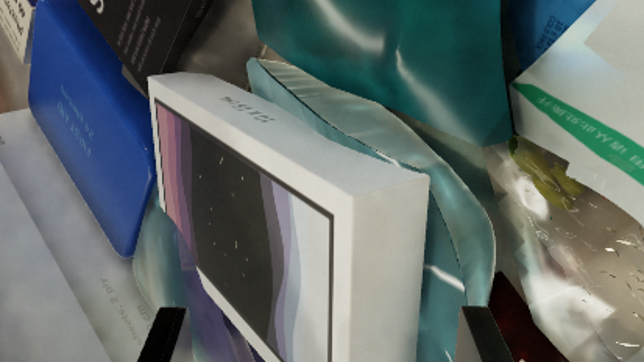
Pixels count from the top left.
(1) Would you say the point at (x=236, y=358) sits under 20 inches away from the camera? True or false?
Solution: True.
(2) What's the distance to the point at (x=445, y=95) from the camera position?
Solution: About 7.3 inches.
(3) The white box at (x=317, y=250) is how far from the camera?
Solution: About 7.4 inches.
(4) What depth would a depth sensor at the camera report for the point at (x=167, y=128)?
Solution: About 11.3 inches.
(5) Can you tell if the point at (x=552, y=11) is closer to the camera than the point at (x=323, y=55)? True or false?
Solution: True.
(6) Find the distance between the point at (x=463, y=58) and the camera.
Solution: About 6.9 inches.
(7) What distance is the point at (x=293, y=345) from the camera at?
Solution: About 8.6 inches.
